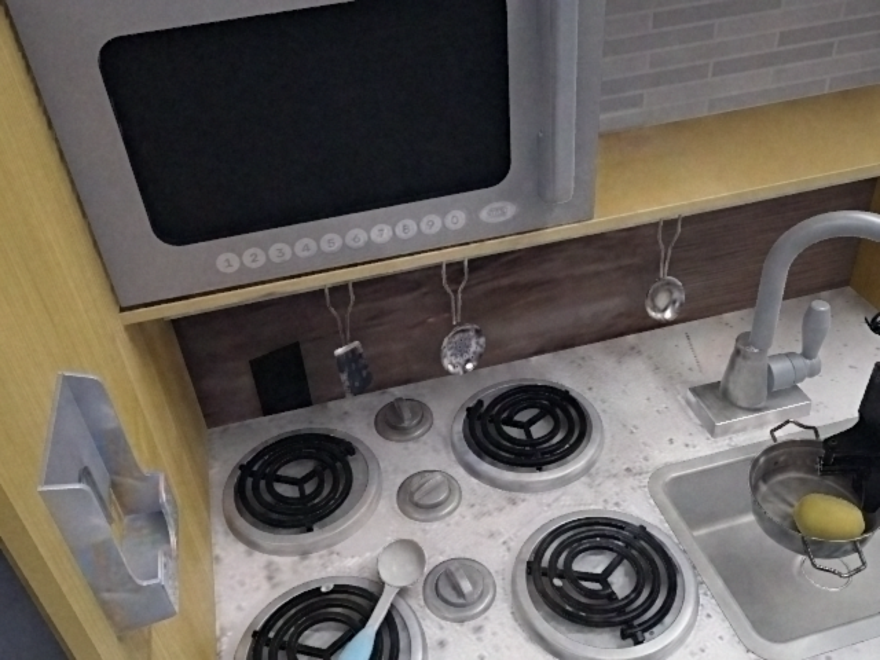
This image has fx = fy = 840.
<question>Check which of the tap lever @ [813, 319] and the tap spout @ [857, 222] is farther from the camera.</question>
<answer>tap lever</answer>
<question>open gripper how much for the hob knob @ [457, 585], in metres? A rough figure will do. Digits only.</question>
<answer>0.03</answer>
